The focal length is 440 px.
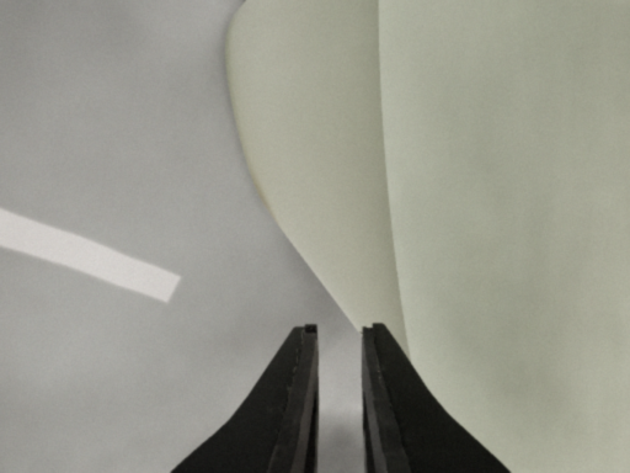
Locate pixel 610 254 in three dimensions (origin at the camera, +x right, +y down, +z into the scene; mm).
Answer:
(50, 3, 75)

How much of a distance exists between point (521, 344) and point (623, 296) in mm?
22

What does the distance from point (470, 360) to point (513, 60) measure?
69 millimetres

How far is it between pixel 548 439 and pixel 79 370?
18.91 inches

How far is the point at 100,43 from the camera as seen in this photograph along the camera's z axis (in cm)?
37.9

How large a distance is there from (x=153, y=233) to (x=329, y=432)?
371mm

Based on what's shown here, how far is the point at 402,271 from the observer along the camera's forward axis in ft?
0.417

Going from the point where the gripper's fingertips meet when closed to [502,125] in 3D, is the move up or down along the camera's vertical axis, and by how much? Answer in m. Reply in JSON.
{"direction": "up", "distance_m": 0.045}

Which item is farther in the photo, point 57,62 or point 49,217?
point 49,217

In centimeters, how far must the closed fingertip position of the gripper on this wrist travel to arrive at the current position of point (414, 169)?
4.5

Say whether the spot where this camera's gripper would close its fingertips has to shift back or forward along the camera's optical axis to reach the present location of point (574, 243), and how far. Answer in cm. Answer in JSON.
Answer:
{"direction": "back", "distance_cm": 2.2}

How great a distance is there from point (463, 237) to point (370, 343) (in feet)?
0.102

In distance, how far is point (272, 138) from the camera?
287mm

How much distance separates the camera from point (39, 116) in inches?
14.97

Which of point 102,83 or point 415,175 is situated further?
point 102,83

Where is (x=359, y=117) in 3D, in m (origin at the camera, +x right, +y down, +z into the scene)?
(0.015, -0.039, 0.145)

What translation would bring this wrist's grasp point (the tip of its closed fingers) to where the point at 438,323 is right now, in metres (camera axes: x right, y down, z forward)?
(0.027, -0.002, 0.017)

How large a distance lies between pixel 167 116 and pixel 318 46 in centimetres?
28.6

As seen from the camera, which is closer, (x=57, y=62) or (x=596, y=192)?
(x=596, y=192)

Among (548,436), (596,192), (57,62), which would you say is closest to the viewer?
(596,192)

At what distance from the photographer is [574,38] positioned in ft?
0.220

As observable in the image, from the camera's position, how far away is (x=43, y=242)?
412 millimetres

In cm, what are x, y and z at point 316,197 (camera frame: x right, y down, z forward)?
(0.1, -2.0, 22.3)

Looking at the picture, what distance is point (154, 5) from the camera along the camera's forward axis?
0.384m

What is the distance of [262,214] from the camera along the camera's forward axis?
479 mm

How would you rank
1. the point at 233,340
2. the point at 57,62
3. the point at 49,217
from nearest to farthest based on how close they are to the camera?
1. the point at 57,62
2. the point at 49,217
3. the point at 233,340

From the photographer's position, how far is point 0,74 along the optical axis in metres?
0.362
